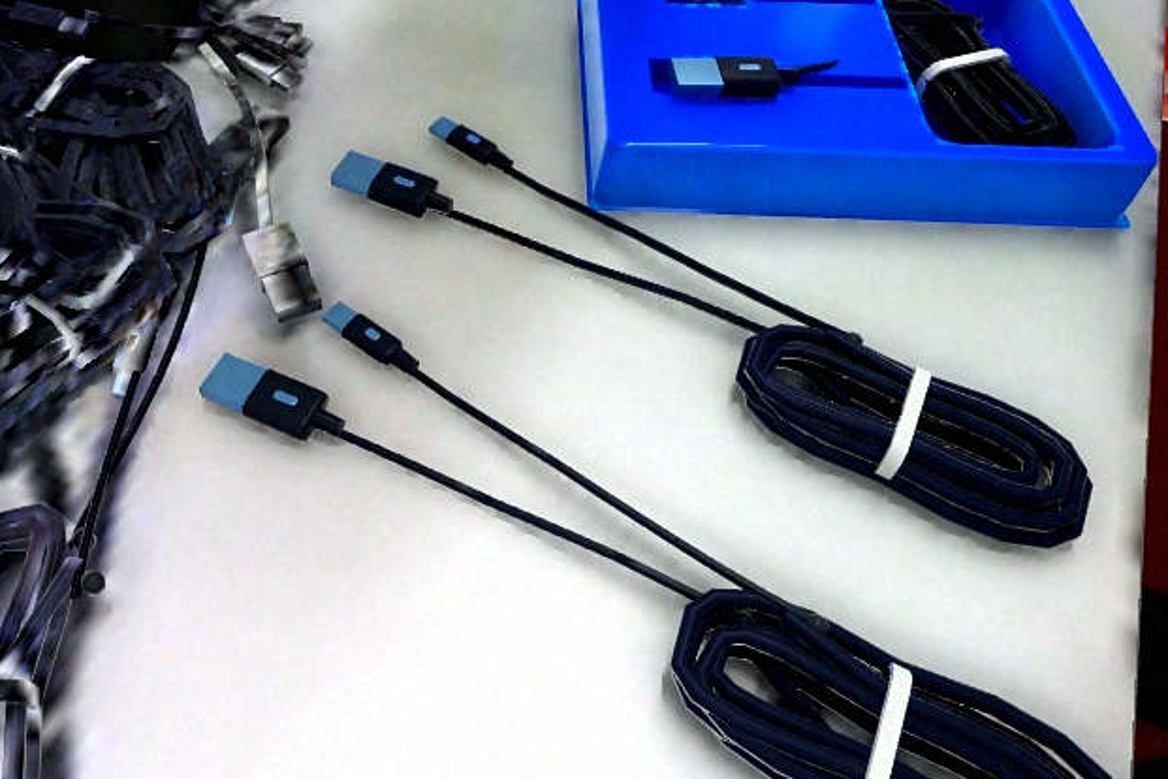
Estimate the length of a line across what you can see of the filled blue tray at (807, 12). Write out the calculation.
Physical size ≈ 14.6 cm
Opposite edges: (581, 73), (1122, 92)
Apparent size = √((1122 − 581)² + (92 − 73)²) = 541 px
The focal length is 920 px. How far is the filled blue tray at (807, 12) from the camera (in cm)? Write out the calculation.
Depth = focal length × physical size / apparent size = 920 × 14.6 / 541 = 24.8 cm
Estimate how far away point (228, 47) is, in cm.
29.0
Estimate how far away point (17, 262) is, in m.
0.227
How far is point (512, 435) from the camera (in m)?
0.207
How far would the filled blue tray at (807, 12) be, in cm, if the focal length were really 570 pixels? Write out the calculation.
Depth = focal length × physical size / apparent size = 570 × 14.6 / 541 = 15.4 cm
